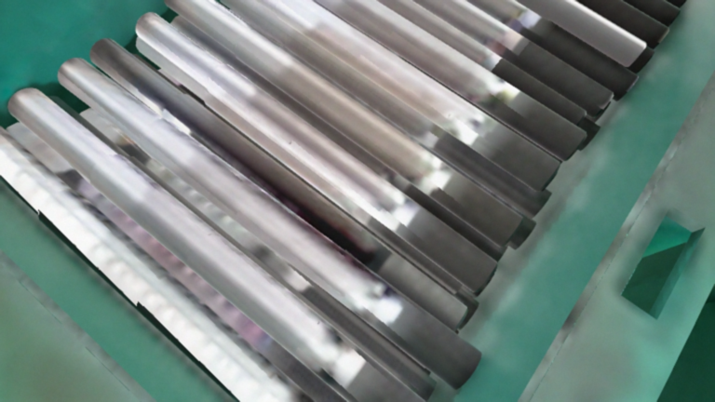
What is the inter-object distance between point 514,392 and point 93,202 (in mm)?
115

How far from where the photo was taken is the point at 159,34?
15.0 centimetres

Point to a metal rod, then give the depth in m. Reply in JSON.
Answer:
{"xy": [599, 25], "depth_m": 0.164}

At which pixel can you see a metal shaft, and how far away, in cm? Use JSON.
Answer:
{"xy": [237, 93], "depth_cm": 14.3}

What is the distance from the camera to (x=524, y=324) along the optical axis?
0.096 metres

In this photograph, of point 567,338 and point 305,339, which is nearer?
point 567,338

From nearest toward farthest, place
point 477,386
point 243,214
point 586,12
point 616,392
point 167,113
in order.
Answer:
point 616,392, point 477,386, point 243,214, point 167,113, point 586,12

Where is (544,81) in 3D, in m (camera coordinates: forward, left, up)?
(0.169, -0.068, 0.044)

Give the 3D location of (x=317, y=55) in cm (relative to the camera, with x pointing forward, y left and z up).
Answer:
(16.0, 1.4, 5.0)

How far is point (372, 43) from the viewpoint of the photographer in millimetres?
148

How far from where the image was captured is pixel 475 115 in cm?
13.9

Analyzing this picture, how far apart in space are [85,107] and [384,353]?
0.518ft

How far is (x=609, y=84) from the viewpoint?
0.167 m

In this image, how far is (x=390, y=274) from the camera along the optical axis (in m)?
0.121

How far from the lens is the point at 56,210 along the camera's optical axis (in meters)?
0.110

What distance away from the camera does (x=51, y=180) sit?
115mm

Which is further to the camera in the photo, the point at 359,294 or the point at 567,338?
the point at 359,294

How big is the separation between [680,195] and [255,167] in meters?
0.100

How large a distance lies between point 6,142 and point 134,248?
0.149ft
